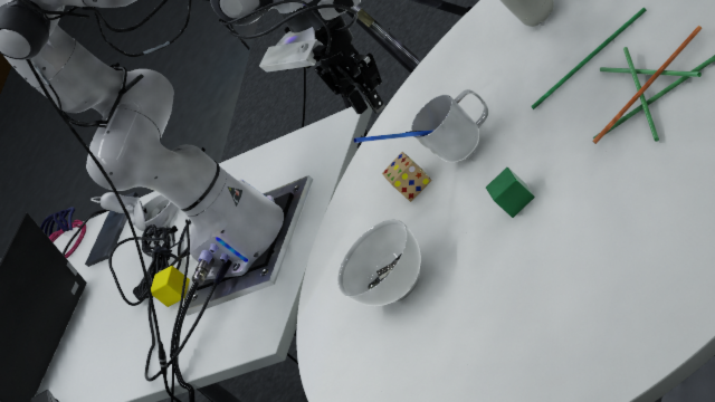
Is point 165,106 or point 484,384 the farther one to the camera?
point 165,106

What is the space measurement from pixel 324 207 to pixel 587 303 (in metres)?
0.85

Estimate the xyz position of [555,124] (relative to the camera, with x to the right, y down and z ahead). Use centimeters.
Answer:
(32.6, -12.6, 304.2)

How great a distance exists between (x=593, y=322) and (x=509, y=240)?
31.2 centimetres

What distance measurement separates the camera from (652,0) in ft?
10.05

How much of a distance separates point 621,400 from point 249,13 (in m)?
0.89

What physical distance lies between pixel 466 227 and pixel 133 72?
719 mm

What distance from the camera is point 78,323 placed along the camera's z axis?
3.88 m

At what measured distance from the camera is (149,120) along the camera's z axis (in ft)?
10.86

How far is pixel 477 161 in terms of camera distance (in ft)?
10.31

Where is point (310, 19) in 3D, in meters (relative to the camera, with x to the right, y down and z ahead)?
(-0.076, -0.290, 2.953)

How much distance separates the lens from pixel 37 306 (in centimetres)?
381.4

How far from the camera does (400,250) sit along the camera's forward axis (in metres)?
3.10

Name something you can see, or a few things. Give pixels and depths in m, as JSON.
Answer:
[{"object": "white bowl", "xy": [378, 241], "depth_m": 3.102}, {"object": "patterned cube", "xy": [399, 176], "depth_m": 3.190}, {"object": "white mug", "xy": [456, 130], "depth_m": 3.118}, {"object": "green block", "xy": [506, 189], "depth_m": 2.935}]

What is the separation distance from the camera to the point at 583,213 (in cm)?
283.4

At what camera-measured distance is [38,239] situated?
3827mm

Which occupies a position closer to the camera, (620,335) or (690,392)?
(620,335)

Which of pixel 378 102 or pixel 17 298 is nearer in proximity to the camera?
pixel 378 102
